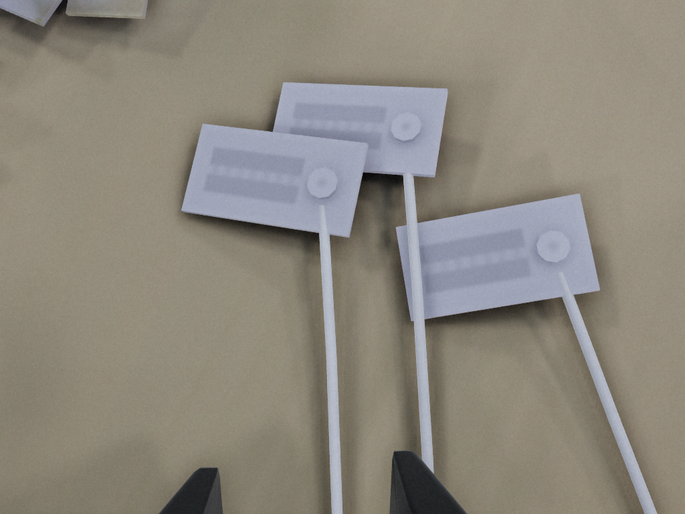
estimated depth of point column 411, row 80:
186 millimetres
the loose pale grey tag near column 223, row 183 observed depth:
167 millimetres
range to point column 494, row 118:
183 millimetres
